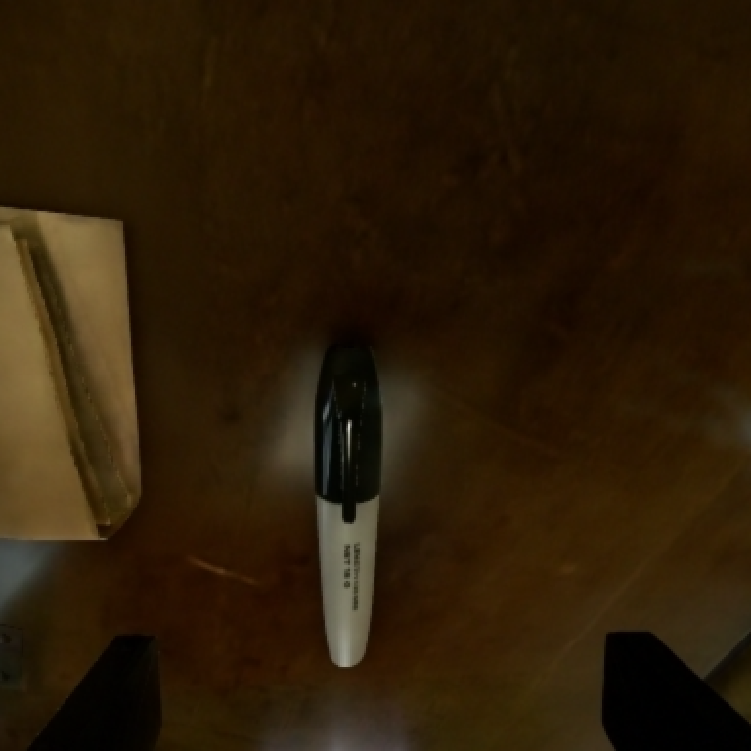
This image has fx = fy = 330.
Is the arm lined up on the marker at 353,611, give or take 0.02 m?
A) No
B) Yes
A)
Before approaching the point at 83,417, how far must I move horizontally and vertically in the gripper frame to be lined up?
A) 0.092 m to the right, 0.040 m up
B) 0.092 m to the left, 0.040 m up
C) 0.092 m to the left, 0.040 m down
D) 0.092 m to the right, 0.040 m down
B)
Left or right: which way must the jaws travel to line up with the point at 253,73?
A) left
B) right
A)
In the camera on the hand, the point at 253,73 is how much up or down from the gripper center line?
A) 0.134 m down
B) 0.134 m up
B)
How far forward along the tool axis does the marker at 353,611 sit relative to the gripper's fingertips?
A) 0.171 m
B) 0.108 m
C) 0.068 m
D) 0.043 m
D)
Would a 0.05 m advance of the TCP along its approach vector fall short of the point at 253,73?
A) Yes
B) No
B)
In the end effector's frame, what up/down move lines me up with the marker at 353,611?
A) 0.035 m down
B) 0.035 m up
A)
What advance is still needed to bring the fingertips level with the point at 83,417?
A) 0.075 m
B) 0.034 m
B)
